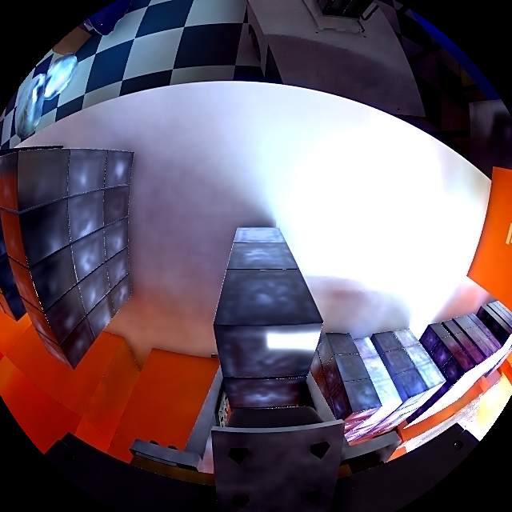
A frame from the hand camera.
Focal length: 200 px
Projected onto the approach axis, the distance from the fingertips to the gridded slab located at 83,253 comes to 18 mm.
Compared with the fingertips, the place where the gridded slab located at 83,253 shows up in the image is higher.
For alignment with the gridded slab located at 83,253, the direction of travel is left.
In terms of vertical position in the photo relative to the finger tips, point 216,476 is further down.
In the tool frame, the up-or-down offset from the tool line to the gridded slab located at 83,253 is 87 mm up.
